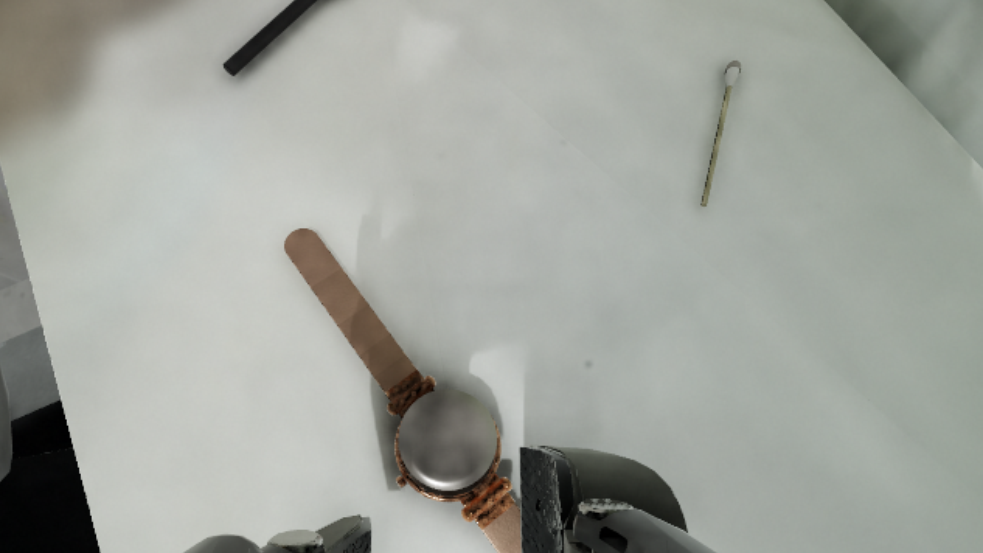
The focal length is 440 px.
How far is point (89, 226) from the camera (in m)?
0.162
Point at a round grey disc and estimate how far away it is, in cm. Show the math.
Pixel: (461, 429)
Edges: (425, 484), (470, 394)
Apparent size = sqrt((470 - 425)^2 + (484 - 394)^2) = 101 px
True size: about 3.0 cm
Distance from the camera = focal length * true size / apparent size = 440 * 3.0 / 101 = 13.1 cm
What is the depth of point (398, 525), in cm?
13.5
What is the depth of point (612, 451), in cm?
14.1
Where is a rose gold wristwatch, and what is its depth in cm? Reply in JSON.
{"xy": [365, 330], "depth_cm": 14.9}
